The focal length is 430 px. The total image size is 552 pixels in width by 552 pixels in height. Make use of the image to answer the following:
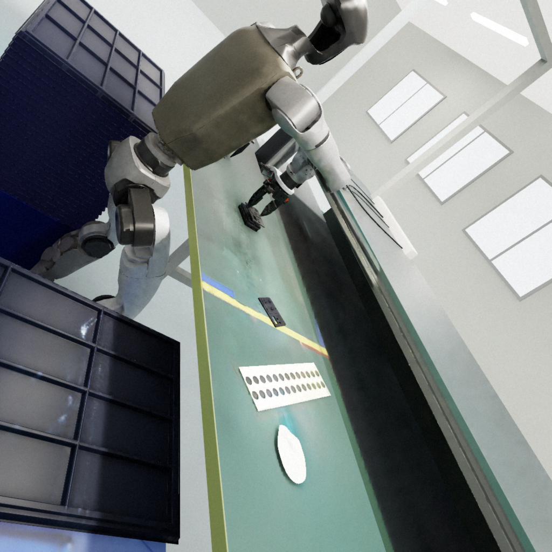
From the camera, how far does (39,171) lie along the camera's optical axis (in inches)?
46.09

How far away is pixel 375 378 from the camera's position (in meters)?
1.169

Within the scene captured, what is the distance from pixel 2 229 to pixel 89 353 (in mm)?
755

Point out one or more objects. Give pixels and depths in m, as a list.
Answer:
- white dotted sheet (262, 384): 0.725 m
- black plate (266, 306): 0.911 m

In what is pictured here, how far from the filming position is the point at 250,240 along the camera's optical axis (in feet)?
3.544

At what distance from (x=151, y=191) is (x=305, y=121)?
380 mm

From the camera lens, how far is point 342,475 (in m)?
0.747

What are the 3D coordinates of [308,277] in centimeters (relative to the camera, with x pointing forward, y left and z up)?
(124.7, -9.4, -0.6)

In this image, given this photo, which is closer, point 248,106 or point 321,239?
point 248,106

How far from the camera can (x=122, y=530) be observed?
609 millimetres

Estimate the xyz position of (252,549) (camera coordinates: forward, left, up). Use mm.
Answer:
(504, 28, -324)

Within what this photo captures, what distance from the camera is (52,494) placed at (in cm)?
56.9

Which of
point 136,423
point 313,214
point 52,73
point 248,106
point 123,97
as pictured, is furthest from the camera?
point 313,214

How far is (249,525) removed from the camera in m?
0.522

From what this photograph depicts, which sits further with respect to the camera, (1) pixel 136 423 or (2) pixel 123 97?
(2) pixel 123 97

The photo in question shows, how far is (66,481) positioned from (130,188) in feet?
1.889

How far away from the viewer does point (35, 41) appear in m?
0.966

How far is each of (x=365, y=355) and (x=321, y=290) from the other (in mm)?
225
